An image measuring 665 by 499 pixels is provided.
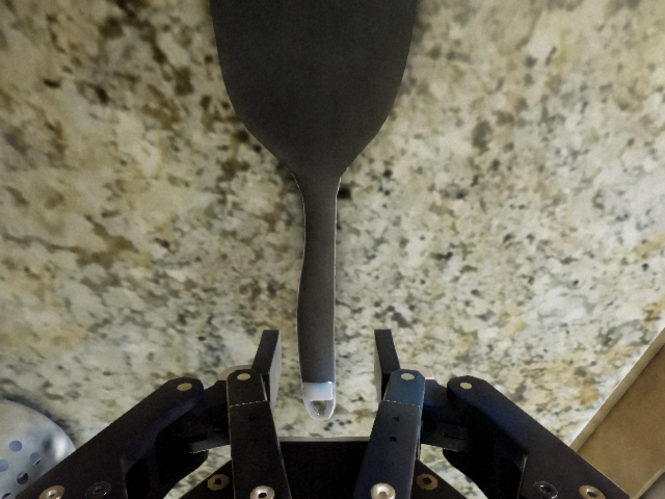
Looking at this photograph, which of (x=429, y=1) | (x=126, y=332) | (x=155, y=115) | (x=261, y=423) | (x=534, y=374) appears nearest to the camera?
(x=261, y=423)

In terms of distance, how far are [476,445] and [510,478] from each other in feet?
0.06

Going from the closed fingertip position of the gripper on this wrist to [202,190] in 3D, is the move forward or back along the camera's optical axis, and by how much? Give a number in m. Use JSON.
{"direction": "forward", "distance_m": 0.055}

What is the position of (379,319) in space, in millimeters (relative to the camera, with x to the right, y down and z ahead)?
(31, 47, 296)

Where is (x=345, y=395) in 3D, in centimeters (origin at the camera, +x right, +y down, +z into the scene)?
(1.0, 10.7, 32.6)

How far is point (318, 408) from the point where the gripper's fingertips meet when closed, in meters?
0.15

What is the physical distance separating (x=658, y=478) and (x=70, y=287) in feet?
2.04

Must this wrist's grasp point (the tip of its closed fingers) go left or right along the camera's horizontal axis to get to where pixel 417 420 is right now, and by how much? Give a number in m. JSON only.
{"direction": "right", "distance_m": 0.025}

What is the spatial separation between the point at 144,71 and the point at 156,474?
0.19 meters

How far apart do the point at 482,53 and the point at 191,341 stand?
246mm

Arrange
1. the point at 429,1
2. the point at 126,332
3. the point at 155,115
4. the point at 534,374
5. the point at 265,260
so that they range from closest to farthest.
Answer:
the point at 429,1, the point at 155,115, the point at 265,260, the point at 126,332, the point at 534,374

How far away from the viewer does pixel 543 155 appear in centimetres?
24.7

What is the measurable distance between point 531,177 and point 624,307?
121 mm

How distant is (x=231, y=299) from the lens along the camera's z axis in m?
0.29

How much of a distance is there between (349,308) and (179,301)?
0.11 metres

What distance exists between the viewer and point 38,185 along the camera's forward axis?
249 mm

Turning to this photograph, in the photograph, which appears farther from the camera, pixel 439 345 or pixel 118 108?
pixel 439 345

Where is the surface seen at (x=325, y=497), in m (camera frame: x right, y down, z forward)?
(-0.002, 0.057, 0.102)

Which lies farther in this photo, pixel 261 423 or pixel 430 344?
pixel 430 344

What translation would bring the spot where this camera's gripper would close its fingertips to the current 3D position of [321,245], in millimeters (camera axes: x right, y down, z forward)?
(-4, -46, 55)

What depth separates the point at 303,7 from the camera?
20.5 centimetres

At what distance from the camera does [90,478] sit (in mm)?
105

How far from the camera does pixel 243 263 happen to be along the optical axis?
10.79 inches

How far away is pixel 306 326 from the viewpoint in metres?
0.28

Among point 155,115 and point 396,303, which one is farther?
point 396,303

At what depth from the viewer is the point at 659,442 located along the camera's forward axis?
1.649 feet

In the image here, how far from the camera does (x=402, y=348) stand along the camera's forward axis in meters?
0.31
